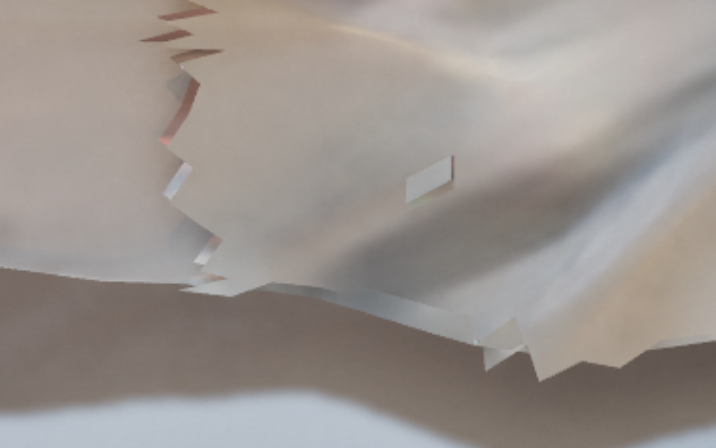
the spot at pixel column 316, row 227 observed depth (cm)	39
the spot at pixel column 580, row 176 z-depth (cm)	38
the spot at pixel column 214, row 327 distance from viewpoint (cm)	43
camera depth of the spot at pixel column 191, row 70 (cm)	39
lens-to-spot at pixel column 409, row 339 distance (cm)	41
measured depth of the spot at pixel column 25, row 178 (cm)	40
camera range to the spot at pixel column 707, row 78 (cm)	37
